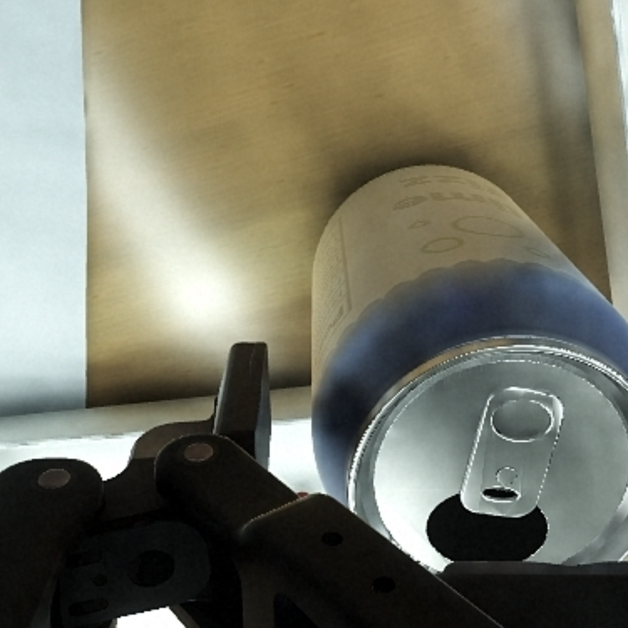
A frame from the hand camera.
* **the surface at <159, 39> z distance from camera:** 0.23 meters.
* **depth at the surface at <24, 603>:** 0.09 meters.
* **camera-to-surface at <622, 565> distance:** 0.10 meters.
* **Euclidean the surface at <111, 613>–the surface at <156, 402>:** 0.16 meters.
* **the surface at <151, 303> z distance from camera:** 0.25 meters.
